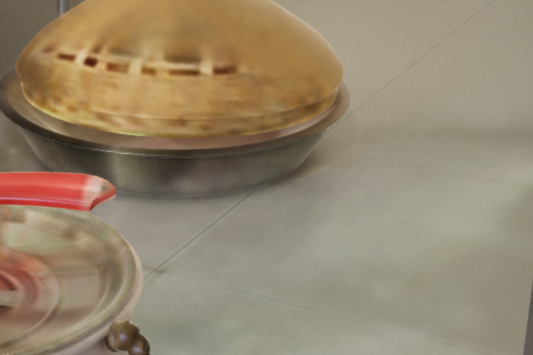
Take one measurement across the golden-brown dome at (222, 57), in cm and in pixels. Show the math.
Actual span ≈ 54.5 cm
Endpoints: (18, 57), (339, 57)
Span in pixels = 339 − 18 = 321 px
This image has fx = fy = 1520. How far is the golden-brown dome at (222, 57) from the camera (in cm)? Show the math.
Depth = focal length × actual span ÷ span in pixels = 1520 × 54.5 ÷ 321 = 258.1 cm
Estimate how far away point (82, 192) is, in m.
1.184
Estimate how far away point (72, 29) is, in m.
2.553
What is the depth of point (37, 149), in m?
2.556
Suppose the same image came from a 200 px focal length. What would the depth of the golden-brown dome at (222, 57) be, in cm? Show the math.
Depth = focal length × actual span ÷ span in pixels = 200 × 54.5 ÷ 321 = 34.0 cm
